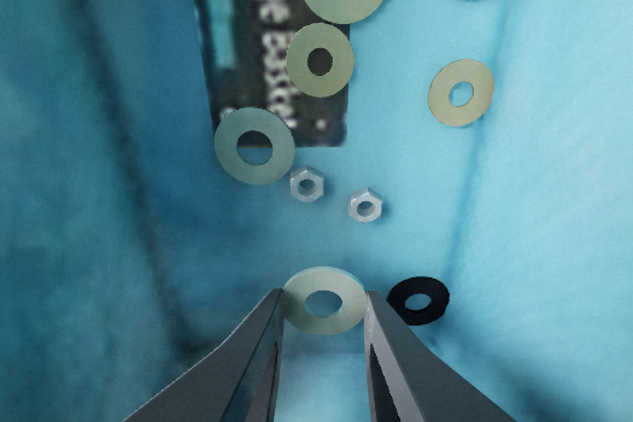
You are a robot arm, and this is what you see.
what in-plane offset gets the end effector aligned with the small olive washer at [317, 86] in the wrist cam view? 0.2 centimetres to the left, then 5.9 centimetres up
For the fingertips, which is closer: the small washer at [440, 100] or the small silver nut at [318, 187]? The small silver nut
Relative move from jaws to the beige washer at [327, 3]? 0.1 centimetres to the right, then 7.8 centimetres up, then 2.1 centimetres forward
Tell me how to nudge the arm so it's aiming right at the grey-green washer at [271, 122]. 1.5 centimetres to the left, then 4.9 centimetres up
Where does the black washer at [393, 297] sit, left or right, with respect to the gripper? Right
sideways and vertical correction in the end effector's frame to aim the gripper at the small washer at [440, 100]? 3.2 centimetres to the right, then 5.5 centimetres up
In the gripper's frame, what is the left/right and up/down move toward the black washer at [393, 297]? 2.6 centimetres to the right, then 1.7 centimetres down
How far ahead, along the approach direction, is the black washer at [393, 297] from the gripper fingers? About 2.2 centimetres
